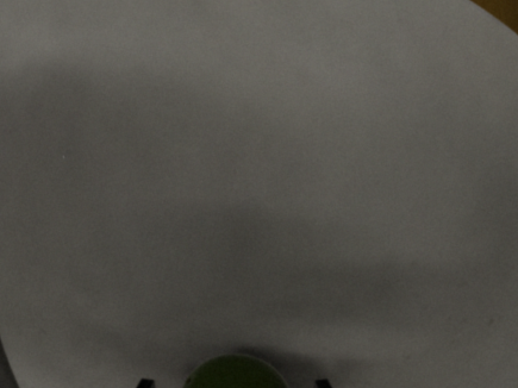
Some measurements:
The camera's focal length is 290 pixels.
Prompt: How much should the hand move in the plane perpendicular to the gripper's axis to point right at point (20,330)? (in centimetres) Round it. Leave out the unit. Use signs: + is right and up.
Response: -16, 1

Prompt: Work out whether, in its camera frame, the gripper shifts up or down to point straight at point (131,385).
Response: down

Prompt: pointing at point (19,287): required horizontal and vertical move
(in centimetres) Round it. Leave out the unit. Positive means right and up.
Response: -14, 5

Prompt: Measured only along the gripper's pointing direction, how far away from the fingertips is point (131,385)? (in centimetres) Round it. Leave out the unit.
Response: 2

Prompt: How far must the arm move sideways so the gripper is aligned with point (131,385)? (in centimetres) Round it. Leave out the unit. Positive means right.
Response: -7

